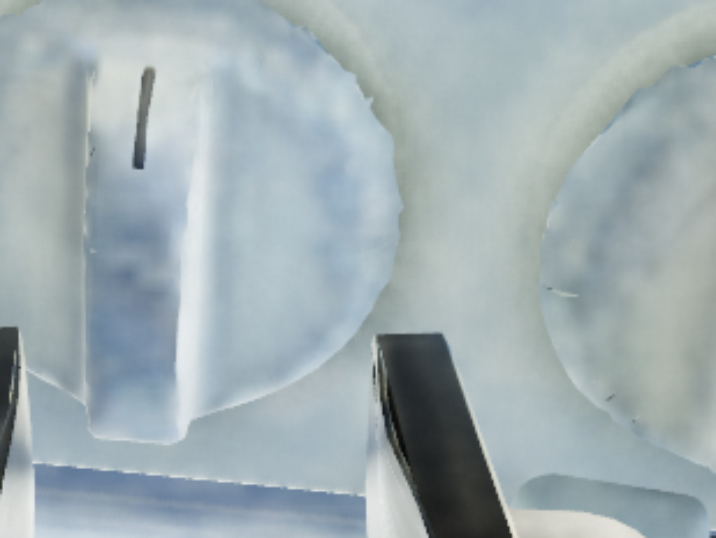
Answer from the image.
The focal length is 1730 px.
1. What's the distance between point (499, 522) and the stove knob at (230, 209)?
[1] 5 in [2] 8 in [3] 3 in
3
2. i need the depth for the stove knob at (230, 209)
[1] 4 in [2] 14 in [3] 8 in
3
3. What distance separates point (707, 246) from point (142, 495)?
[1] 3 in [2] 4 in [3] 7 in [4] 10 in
2
